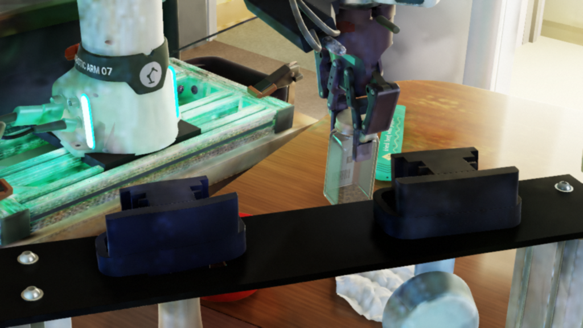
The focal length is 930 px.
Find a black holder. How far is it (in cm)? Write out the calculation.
Pixel: (488, 195)
Edges: (372, 198), (518, 186)
Apparent span = sqrt((518 - 372)^2 + (198 - 186)^2) = 146 px
True span ≈ 9.7 cm
Depth = focal length * true span / apparent span = 930 * 9.7 / 146 = 61.8 cm
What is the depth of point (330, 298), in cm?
101.6
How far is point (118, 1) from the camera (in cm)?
117.7
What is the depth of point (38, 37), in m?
1.333
